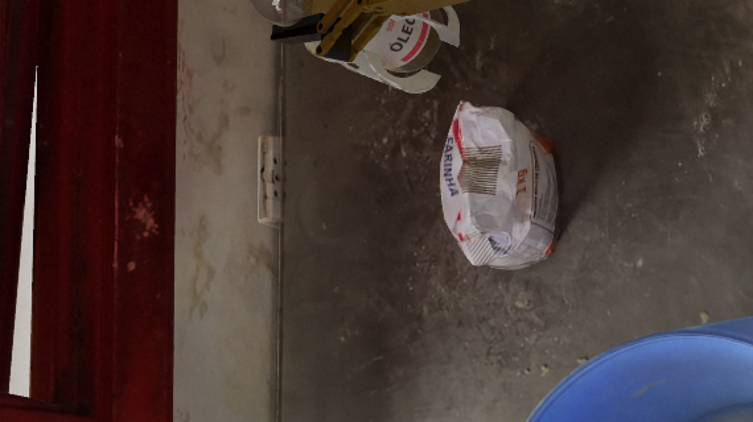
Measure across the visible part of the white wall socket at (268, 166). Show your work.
Physical size: about 8.3 cm
Opposite edges: (268, 133), (268, 225)
Apparent size = 225 - 133 = 92 px
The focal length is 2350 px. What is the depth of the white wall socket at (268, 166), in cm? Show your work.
Depth = focal length * physical size / apparent size = 2350 * 8.3 / 92 = 212.0 cm
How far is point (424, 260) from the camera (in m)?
2.03
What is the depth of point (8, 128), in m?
2.00
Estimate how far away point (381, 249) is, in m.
2.05
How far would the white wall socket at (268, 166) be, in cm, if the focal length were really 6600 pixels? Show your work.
Depth = focal length * physical size / apparent size = 6600 * 8.3 / 92 = 595.4 cm
